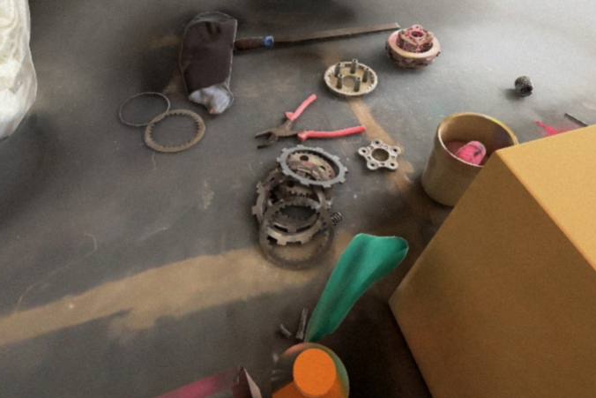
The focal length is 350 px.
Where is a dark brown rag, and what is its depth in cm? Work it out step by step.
Location: (202, 57)
Endpoints: (179, 60), (231, 63)
Apparent size = sqrt((231 - 179)^2 + (63 - 60)^2) = 52 px
Actual size ≈ 11.2 cm
Distance = focal length * actual size / apparent size = 350 * 11.2 / 52 = 75.4 cm
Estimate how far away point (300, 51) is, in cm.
78.2
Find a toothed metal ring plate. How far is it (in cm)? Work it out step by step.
Location: (295, 265)
Endpoints: (259, 232), (334, 232)
Apparent size = 334 - 259 = 75 px
Actual size ≈ 11.1 cm
Distance = focal length * actual size / apparent size = 350 * 11.1 / 75 = 51.8 cm
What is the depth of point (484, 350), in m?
0.285
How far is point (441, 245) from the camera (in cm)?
30.7
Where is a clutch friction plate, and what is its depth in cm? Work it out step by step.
Location: (299, 225)
Endpoints: (271, 224), (316, 222)
Apparent size = sqrt((316 - 271)^2 + (224 - 222)^2) = 45 px
Actual size ≈ 6.8 cm
Distance = focal length * actual size / apparent size = 350 * 6.8 / 45 = 52.9 cm
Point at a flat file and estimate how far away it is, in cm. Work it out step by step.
Location: (256, 41)
Endpoints: (233, 46), (398, 25)
Apparent size = sqrt((398 - 233)^2 + (46 - 25)^2) = 166 px
Actual size ≈ 39.2 cm
Distance = focal length * actual size / apparent size = 350 * 39.2 / 166 = 82.7 cm
